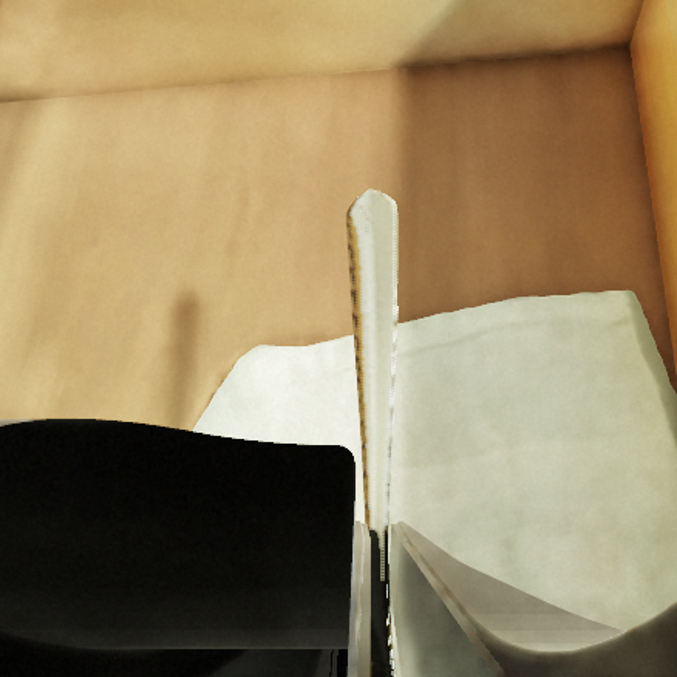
- pixel (x=376, y=656) distance to camera: 0.12 m
- distance pixel (x=569, y=158) to pixel (x=107, y=523): 0.30 m
- farther target (pixel (x=337, y=40), pixel (x=589, y=598)): Pixel (x=337, y=40)
- deeper of pixel (x=379, y=229) and pixel (x=569, y=158): Pixel (x=569, y=158)
- depth to pixel (x=34, y=96): 0.36 m
- pixel (x=376, y=656) → pixel (x=589, y=598) length: 0.13 m
